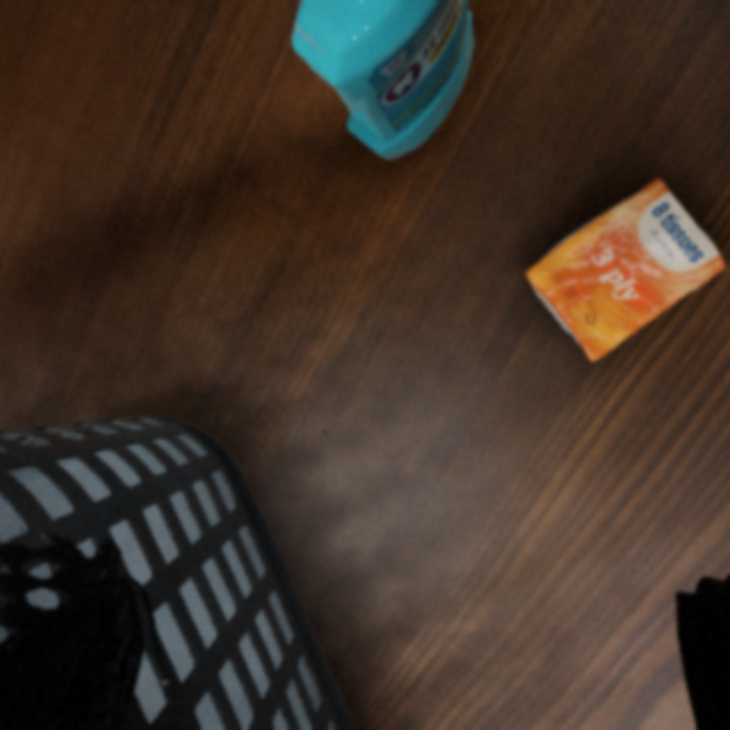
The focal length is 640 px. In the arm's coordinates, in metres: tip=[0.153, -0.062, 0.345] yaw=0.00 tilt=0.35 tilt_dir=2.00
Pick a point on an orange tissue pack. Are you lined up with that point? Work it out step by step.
Orange tissue pack: pixel (619, 245)
Going straight down, the gripper lands at: (477, 390)
Error right in the picture: about 0.067 m
Error up in the picture: about 0.075 m
Picture right, in the arm's axes = (cos(yaw), sin(yaw)) = (cos(0.00), sin(0.00)) = (1.000, 0.000)
Picture up, in the arm's axes = (-sin(yaw), cos(yaw)) = (0.000, 1.000)
Move = error right * picture right + error up * picture up = 0.067 * (1.000, 0.000) + 0.075 * (0.000, 1.000) = (0.067, 0.075) m
Target = tip + move = (0.153, -0.062) + (0.067, 0.075) = (0.220, 0.013) m
Length of the move = sqrt(0.067^2 + 0.075^2) = 0.101 m
Lined up (within 0.02 m)? 0.101 >= 0.02, so no
